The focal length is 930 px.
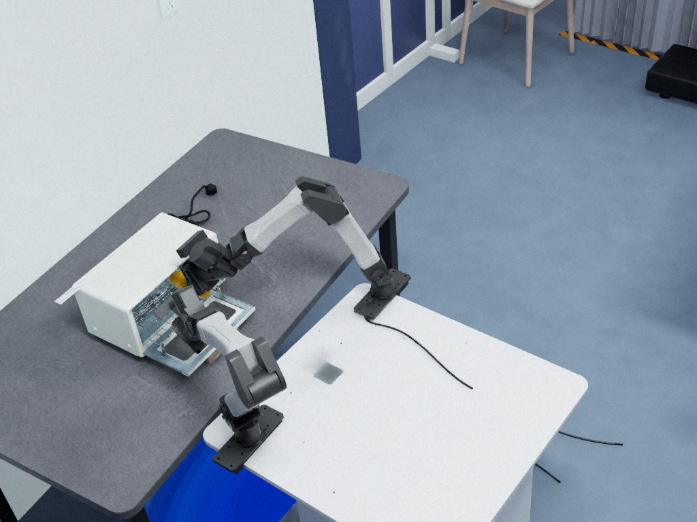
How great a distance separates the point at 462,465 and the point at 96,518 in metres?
1.444

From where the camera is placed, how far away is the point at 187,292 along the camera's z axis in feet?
7.109

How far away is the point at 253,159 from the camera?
320.2 centimetres

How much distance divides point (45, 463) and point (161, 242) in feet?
2.158

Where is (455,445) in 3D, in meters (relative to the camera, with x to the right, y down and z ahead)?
(0.253, 0.438, 2.216)

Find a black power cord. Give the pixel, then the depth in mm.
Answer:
(213, 189), 3047 mm

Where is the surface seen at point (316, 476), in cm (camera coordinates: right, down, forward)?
(-7.5, 50.3, 218.2)

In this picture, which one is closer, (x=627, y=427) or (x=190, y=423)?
(x=190, y=423)

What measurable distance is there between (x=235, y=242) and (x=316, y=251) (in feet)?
1.528

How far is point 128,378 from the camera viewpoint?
8.101ft

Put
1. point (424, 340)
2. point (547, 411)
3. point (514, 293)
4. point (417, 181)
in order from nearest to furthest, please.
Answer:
point (547, 411) < point (424, 340) < point (514, 293) < point (417, 181)

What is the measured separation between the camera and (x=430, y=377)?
2.387 meters

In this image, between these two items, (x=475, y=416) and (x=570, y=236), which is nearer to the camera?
(x=475, y=416)

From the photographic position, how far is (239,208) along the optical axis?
299.7cm

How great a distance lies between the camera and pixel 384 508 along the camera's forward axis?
6.885ft

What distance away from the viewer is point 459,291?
3736mm

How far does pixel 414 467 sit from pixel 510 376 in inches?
14.55

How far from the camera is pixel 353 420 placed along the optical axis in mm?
2301
